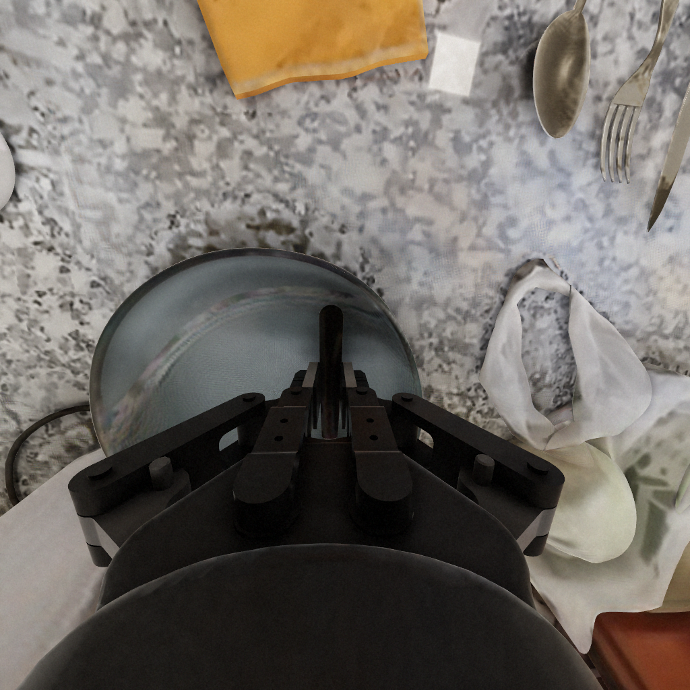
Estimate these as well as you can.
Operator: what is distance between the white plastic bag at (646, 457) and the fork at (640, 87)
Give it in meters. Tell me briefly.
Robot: Roughly 0.246 m.
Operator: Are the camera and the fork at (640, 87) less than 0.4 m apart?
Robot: Yes
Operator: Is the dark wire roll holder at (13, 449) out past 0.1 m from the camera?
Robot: Yes
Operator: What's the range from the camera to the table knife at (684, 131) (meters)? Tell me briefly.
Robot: Roughly 0.169 m.
